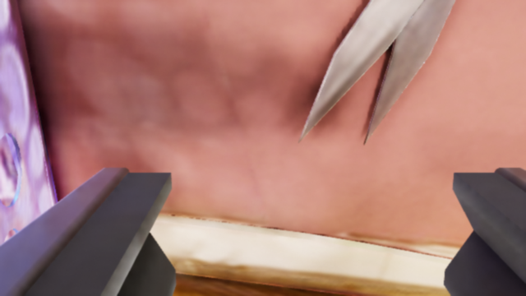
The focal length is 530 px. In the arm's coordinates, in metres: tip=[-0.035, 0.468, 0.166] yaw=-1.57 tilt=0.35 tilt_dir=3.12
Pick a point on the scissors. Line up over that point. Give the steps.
Scissors: pixel (376, 31)
Spot straight below the gripper: (290, 17)
Offset right in the image ≈ 0.030 m
Offset up in the image ≈ -0.002 m
Image right, in the arm's axes = (cos(yaw), sin(yaw)) = (cos(-1.57), sin(-1.57)) = (0.001, -1.000)
Image up, in the arm's axes = (-sin(yaw), cos(yaw)) = (1.000, 0.001)
Move = offset right × image right + offset up × image up = 0.030 × (0.001, -1.000) + (-0.002) × (1.000, 0.001) = (-0.002, -0.030) m
Target = tip + move = (-0.035, 0.468) + (-0.002, -0.030) = (-0.037, 0.438) m
Distance to move = √((-0.002)² + (-0.030)²) = 0.030 m
Already lined up (within 0.02 m)? 0.030 ≥ 0.02, so no
